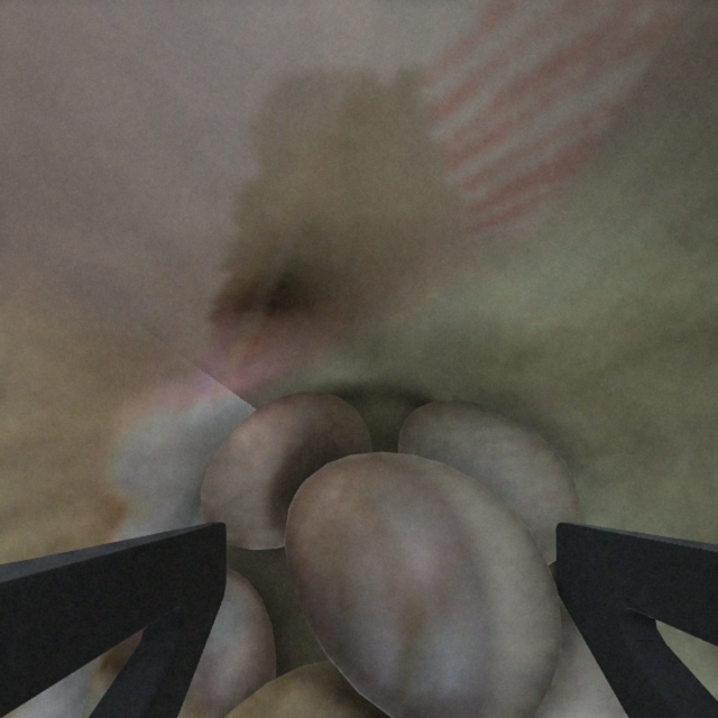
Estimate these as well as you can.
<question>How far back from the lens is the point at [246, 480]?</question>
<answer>Around 7.8 cm.</answer>
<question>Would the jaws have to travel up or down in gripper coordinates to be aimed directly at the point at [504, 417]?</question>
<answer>Up.</answer>
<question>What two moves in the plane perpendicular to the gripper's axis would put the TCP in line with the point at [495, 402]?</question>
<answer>Right: 4.0 cm, then up: 2.5 cm.</answer>
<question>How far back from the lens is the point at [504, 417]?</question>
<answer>Around 8.8 cm.</answer>
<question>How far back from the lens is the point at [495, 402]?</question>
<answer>Around 10.3 cm.</answer>
